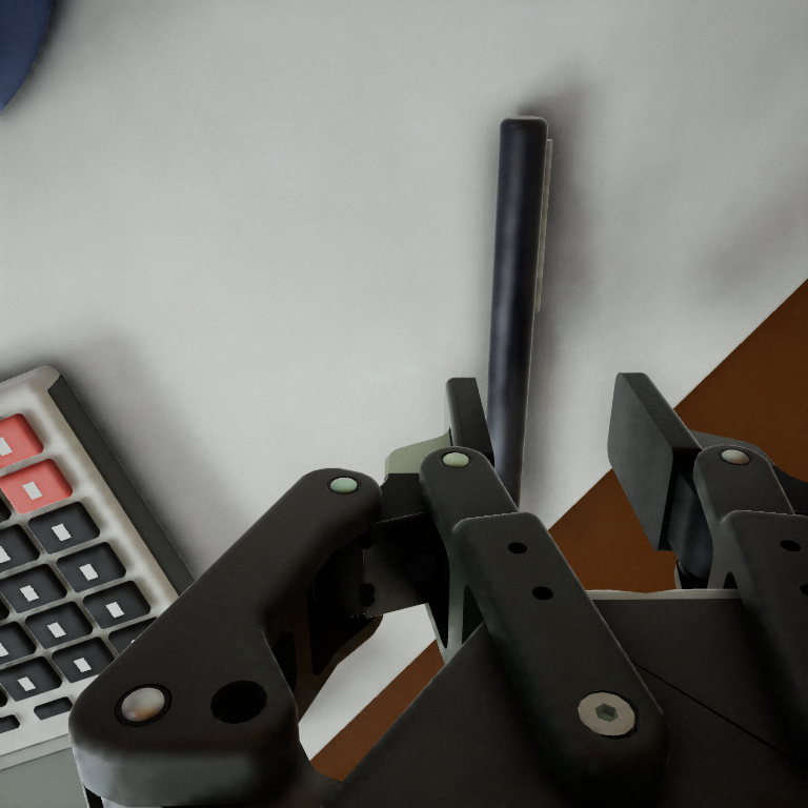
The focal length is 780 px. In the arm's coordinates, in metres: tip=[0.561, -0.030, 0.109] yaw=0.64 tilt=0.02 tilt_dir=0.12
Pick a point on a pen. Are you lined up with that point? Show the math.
Pen: pixel (531, 190)
Going straight down, the gripper lands at: (526, 376)
Error right in the picture ≈ -0.004 m
Error up in the picture ≈ 0.047 m
Picture right, in the arm's axes = (cos(yaw), sin(yaw)) = (cos(0.64), sin(0.64)) = (0.802, 0.597)
Picture up, in the arm's axes = (-sin(yaw), cos(yaw)) = (-0.597, 0.802)
Move = error right * picture right + error up * picture up = -0.004 * (0.802, 0.597) + 0.047 * (-0.597, 0.802) = (-0.031, 0.035) m
Target = tip + move = (0.561, -0.030) + (-0.031, 0.035) = (0.530, 0.005) m
Distance to move = sqrt((-0.031)^2 + 0.035^2) = 0.047 m
Lined up (within 0.02 m)? 0.047 >= 0.02, so no
